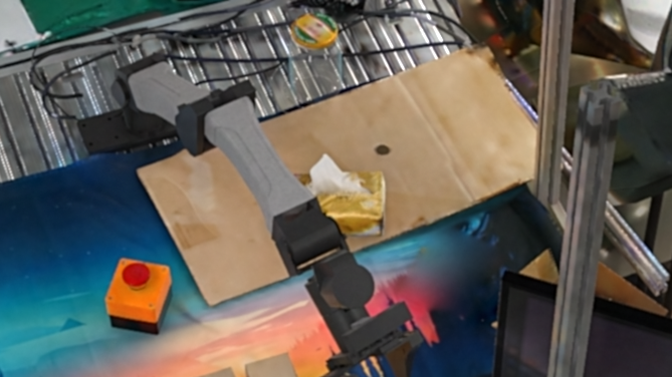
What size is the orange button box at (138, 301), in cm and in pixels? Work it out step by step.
Actual size ~ 10.3 cm
Opposite edges: (133, 330), (145, 262)
Size in pixels = sqrt((145 - 133)**2 + (330 - 262)**2) = 69 px
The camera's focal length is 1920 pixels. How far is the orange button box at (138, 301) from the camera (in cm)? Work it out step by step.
Depth = focal length * actual size / size in pixels = 1920 * 10.3 / 69 = 286.6 cm
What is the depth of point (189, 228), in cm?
282.7
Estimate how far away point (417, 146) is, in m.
2.922
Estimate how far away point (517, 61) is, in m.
3.681
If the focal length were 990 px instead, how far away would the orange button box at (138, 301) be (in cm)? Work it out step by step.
Depth = focal length * actual size / size in pixels = 990 * 10.3 / 69 = 147.8 cm
